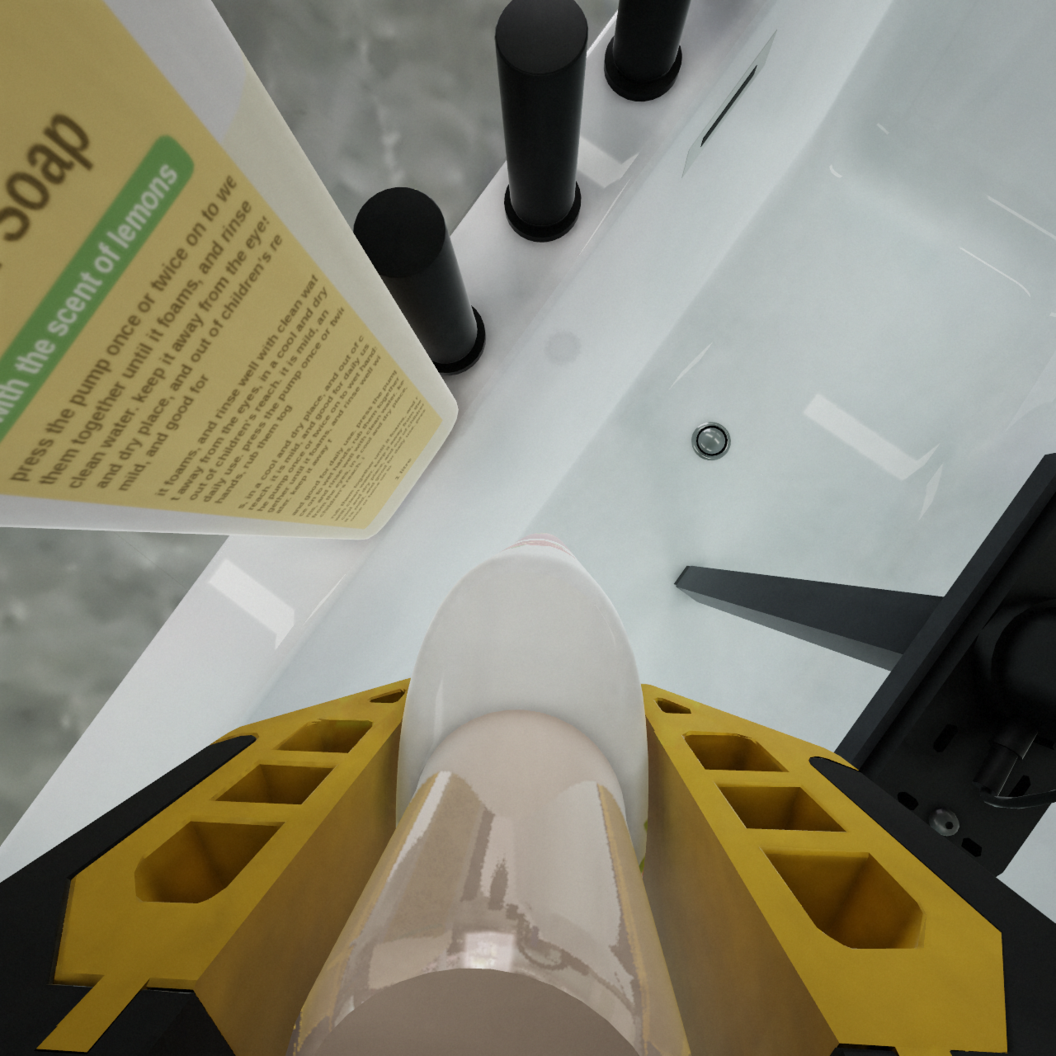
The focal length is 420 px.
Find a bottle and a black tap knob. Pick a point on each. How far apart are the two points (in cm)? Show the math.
Bottle: pixel (491, 657), depth ≈ 6.1 cm
Black tap knob: pixel (538, 30), depth ≈ 16.4 cm
Difference in the image plane ≈ 21.4 cm
Depth difference = 16.4 - 6.1 = 10.3 cm
Total distance = sqrt(difference in the image plane^2 + depth difference^2) = sqrt(21.4^2 + 10.3^2) = 23.7 cm
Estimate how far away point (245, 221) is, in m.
0.08
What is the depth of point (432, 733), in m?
0.06
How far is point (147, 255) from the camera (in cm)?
6.8
